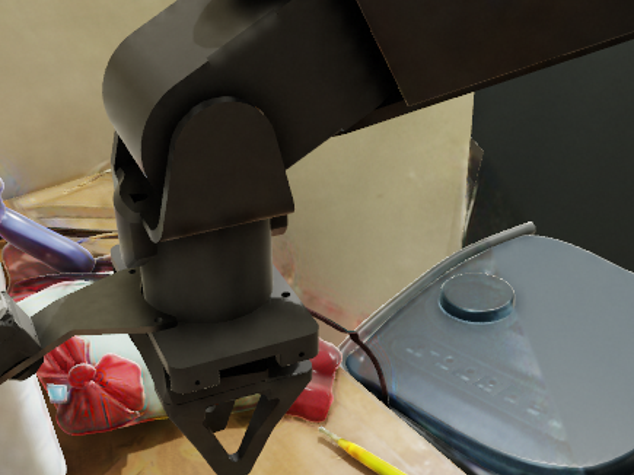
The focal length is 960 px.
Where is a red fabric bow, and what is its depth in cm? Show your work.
Position in the image: (88, 402)
Edges: (51, 401), (136, 364)
Span in pixels = √((136 - 51)² + (401 - 364)²) = 93 px
Physical span ≈ 5.4 cm
Distance from the camera = focal length · physical span / span in pixels = 960 · 5.4 / 93 = 55.7 cm
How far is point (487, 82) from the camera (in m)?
0.36
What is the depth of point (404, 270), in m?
1.23
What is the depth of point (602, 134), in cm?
136.3
